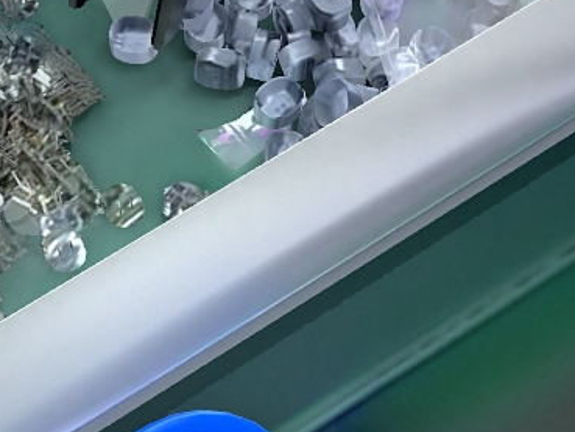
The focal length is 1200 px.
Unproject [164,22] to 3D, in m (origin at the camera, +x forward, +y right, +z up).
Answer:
(0.627, -0.065, 0.101)

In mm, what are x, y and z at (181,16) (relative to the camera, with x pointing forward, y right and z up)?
(646, -57, 108)

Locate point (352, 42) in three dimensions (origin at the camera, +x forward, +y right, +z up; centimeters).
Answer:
(67.8, 3.6, 9.7)

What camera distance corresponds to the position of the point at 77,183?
0.65m

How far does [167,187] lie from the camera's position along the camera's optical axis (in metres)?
0.66

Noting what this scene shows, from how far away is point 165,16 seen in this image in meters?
0.62

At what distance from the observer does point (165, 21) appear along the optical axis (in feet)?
2.05

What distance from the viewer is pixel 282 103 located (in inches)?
26.95

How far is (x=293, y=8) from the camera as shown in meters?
0.68

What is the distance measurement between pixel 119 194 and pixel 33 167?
0.163ft

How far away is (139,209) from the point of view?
0.66 meters

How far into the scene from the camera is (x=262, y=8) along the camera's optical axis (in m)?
0.69

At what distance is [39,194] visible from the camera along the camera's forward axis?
650 mm
